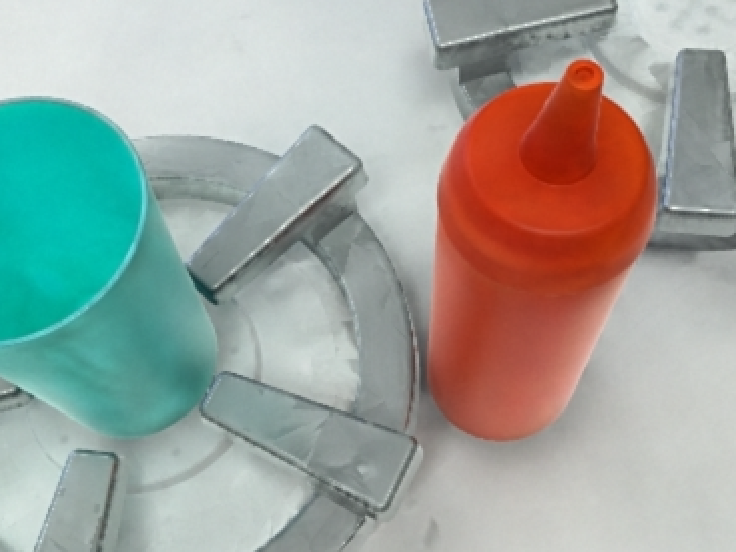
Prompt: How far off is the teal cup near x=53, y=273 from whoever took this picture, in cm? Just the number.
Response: 21.5

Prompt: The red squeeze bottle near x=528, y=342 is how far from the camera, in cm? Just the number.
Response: 16.6

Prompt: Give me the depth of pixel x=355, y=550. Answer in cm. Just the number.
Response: 21.3

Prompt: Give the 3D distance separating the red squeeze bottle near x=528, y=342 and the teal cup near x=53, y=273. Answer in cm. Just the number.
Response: 11.0

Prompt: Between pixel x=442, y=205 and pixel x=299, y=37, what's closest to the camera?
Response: pixel x=442, y=205

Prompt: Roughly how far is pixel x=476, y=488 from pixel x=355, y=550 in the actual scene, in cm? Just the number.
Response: 3.1

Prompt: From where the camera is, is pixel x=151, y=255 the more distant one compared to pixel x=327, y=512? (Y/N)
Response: N.

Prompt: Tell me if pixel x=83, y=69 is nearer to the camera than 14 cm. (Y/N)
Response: N.

